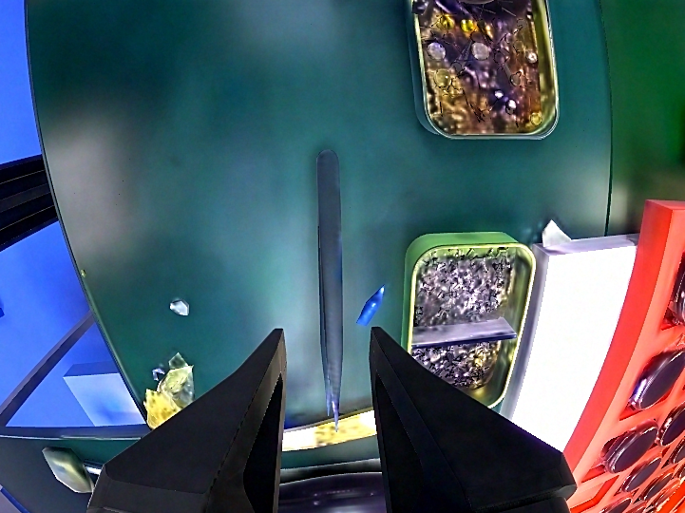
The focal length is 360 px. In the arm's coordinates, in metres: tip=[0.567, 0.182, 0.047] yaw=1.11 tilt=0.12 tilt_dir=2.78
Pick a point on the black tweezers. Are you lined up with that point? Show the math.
Black tweezers: at (326, 256)
Where the gripper would land: (326, 288)
Offset right in the image ~ 0.000 m
Offset up in the image ~ 0.014 m
Image right, in the arm's axes = (cos(yaw), sin(yaw)) = (cos(1.11), sin(1.11)) = (0.445, 0.896)
Image up, in the arm's axes = (-sin(yaw), cos(yaw)) = (-0.896, 0.445)
Move = offset right * image right + offset up * image up = 0.000 * (0.445, 0.896) + 0.014 * (-0.896, 0.445) = (-0.013, 0.006) m
Goal = tip + move = (0.567, 0.182) + (-0.013, 0.006) = (0.554, 0.188) m
Distance to move = sqrt((-0.013)**2 + 0.006**2) = 0.014 m
Lined up (within 0.02 m)? 0.014 < 0.02, so yes
